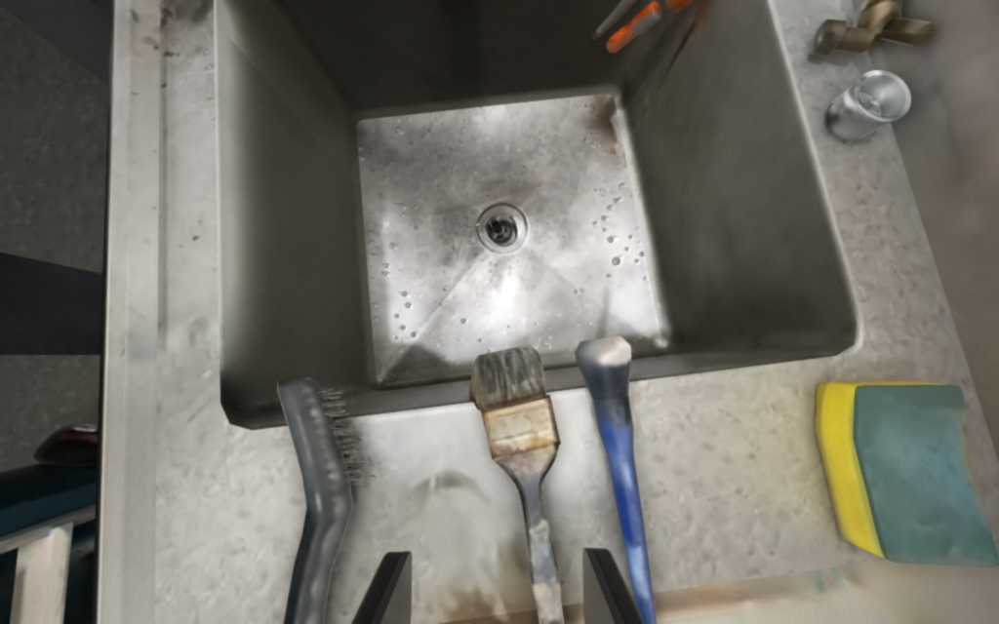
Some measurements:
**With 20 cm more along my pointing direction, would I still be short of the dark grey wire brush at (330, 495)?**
no

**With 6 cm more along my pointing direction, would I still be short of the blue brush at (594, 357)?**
yes

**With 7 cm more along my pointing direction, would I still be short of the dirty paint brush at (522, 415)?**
yes

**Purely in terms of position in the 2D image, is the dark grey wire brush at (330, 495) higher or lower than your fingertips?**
higher

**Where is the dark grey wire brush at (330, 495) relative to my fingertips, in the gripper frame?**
left: 11.5 cm, down: 4.3 cm, forward: 13.6 cm

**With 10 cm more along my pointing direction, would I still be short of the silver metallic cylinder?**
yes

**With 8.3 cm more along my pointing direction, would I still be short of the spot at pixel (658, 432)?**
yes

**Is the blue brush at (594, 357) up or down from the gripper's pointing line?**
up

